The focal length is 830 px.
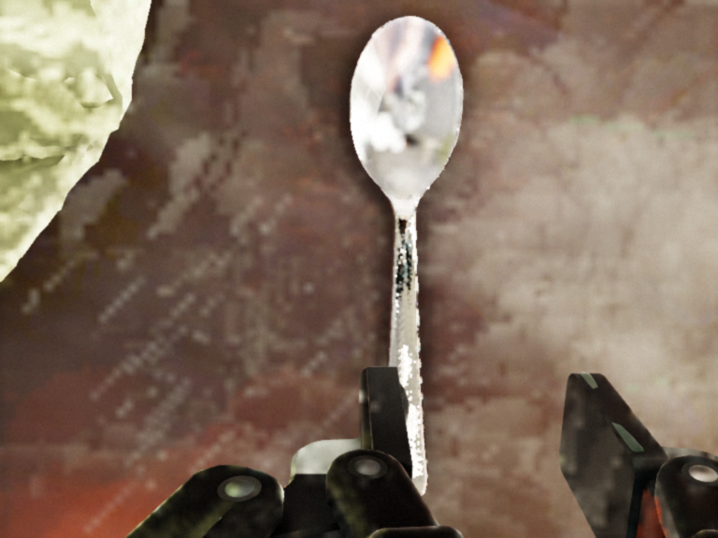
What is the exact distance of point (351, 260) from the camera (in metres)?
0.231

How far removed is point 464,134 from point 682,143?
0.062 m

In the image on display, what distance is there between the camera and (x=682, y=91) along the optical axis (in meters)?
0.232

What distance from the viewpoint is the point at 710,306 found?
0.238 metres

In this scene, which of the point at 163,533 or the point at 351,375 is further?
the point at 351,375

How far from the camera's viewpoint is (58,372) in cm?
23.0

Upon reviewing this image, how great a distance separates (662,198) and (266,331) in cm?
11.8

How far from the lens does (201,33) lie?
0.733 ft

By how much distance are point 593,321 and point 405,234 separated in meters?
0.061

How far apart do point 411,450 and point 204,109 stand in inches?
4.38

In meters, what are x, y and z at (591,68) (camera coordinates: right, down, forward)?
(0.065, -0.056, 0.230)

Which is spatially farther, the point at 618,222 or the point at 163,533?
the point at 618,222

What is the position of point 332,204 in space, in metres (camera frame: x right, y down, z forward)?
(-0.007, -0.018, 0.230)

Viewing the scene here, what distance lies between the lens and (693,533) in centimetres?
10.7

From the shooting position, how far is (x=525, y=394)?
23.8 centimetres

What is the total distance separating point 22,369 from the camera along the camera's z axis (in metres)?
0.229

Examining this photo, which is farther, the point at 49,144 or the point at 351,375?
the point at 351,375
